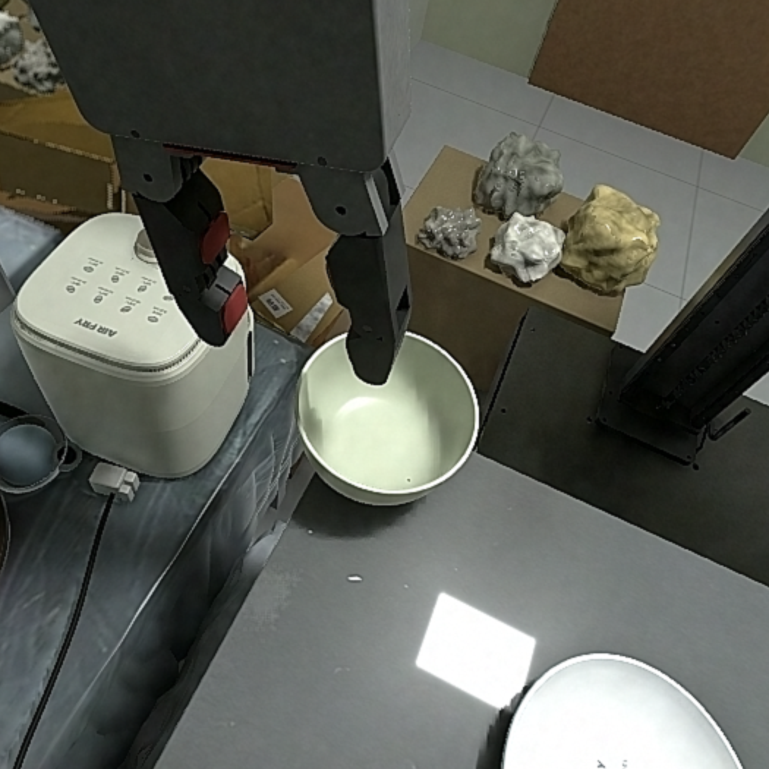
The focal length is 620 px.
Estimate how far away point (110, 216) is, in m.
0.68
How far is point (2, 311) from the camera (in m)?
0.91
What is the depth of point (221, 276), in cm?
46.0
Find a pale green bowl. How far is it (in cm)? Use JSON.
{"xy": [438, 418], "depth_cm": 56.0}
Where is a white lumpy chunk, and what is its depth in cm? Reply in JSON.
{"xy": [532, 245], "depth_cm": 124.3}
